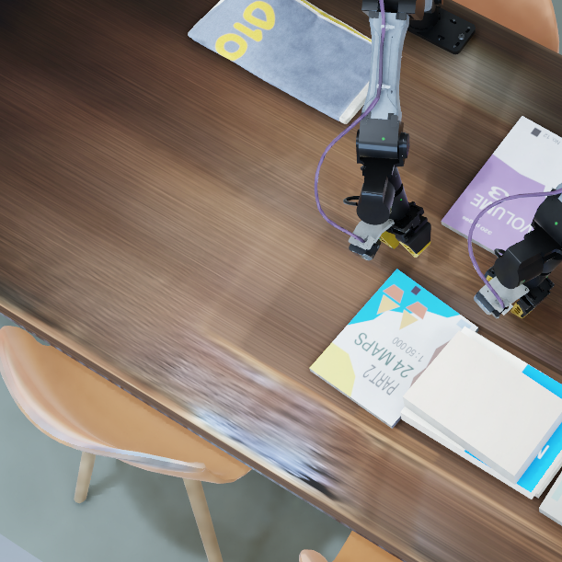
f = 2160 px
- the point at <480, 417> range from camera (meters): 3.57
- the grey-blue towel near <243, 22> depth estimate (meters): 4.08
- the point at <249, 511> distance from the grey-blue towel near <243, 22> (meters): 1.02
